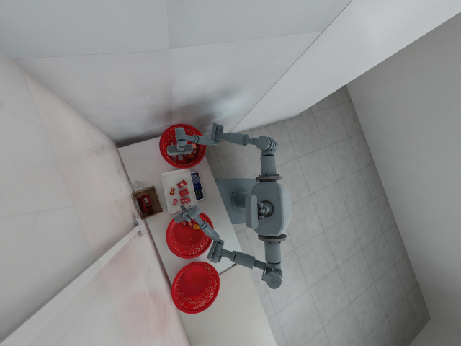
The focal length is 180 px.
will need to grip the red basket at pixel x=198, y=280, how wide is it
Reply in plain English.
Something like 0.3 meters.
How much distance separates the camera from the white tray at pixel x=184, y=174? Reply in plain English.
1.4 meters from the camera.
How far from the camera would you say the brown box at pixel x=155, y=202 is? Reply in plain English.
Looks like 1.4 meters.
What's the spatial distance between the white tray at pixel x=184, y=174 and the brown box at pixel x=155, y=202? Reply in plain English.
It's about 0.3 meters.
